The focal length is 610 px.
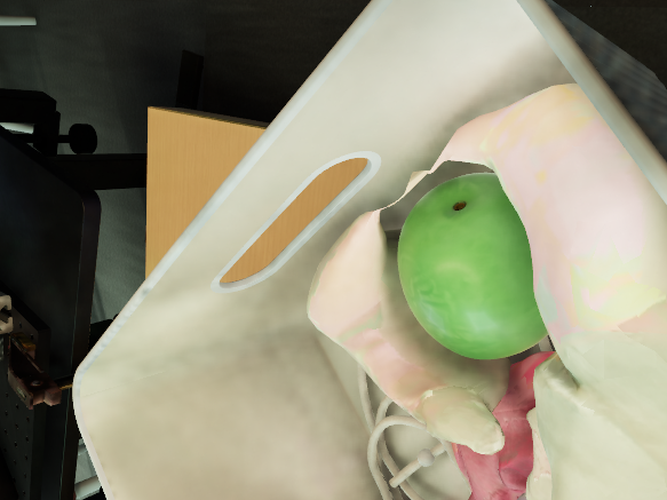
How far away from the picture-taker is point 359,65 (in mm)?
181

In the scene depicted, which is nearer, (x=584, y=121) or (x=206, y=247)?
(x=584, y=121)

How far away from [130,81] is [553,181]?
6.141ft

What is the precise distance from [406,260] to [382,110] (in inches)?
2.84

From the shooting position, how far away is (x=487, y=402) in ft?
0.860

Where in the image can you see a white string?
(427, 455)

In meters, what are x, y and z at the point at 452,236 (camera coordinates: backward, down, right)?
(-0.241, -0.006, 0.048)

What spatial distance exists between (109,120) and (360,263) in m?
1.900

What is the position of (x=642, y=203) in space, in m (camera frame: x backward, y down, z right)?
(-0.177, -0.014, 0.093)

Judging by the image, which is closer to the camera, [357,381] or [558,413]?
[558,413]

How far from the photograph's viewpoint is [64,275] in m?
0.594

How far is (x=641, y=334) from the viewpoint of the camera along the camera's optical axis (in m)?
0.174

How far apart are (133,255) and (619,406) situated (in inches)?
76.68

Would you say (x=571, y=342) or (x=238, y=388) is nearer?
(x=571, y=342)

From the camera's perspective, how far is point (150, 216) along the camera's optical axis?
21.49 inches

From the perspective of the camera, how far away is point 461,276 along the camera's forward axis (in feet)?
0.779

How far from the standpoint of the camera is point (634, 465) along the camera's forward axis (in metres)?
0.179

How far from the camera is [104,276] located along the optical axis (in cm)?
213.2
